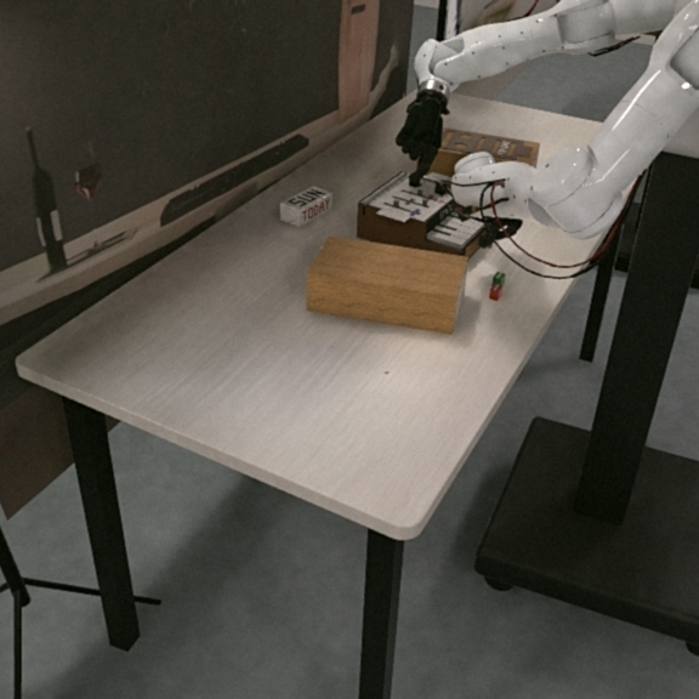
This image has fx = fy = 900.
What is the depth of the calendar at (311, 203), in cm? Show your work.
Physical size ≈ 12.8 cm
Edges: (280, 219), (332, 193)
Apparent size = √((332 − 280)² + (219 − 193)²) = 58 px
Depth = focal length × physical size / apparent size = 900 × 12.8 / 58 = 198.6 cm
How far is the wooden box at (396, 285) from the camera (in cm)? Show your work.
Physical size ≈ 27.8 cm
Edges: (308, 271), (463, 296)
Apparent size = √((463 − 308)² + (296 − 271)²) = 157 px
Depth = focal length × physical size / apparent size = 900 × 27.8 / 157 = 159.4 cm
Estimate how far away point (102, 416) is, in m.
1.564
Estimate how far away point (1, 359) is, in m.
1.467
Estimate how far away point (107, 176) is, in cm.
158.1
